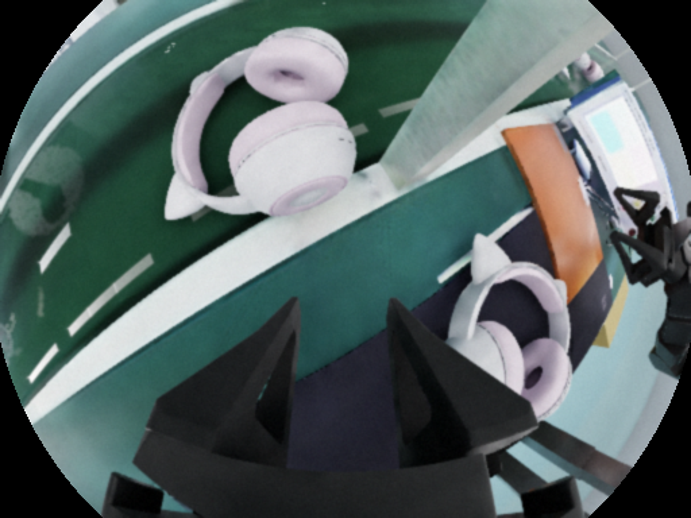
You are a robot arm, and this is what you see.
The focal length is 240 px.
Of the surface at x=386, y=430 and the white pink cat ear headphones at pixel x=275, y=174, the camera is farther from the surface at x=386, y=430.
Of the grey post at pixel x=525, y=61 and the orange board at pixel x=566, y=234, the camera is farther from the orange board.
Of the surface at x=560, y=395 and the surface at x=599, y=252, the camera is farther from the surface at x=599, y=252.
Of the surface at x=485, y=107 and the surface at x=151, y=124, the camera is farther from the surface at x=151, y=124.
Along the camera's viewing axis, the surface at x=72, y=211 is 177 millimeters out.
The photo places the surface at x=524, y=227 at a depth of 252 millimeters.
